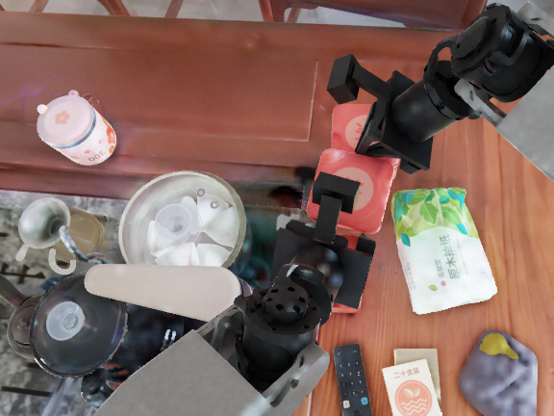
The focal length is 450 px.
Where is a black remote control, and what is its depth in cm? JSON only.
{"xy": [359, 396], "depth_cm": 56.1}
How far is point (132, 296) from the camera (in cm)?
46.9
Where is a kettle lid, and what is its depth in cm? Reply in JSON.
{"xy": [96, 325], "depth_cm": 50.5}
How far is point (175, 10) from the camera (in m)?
1.544
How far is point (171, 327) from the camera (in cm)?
61.3
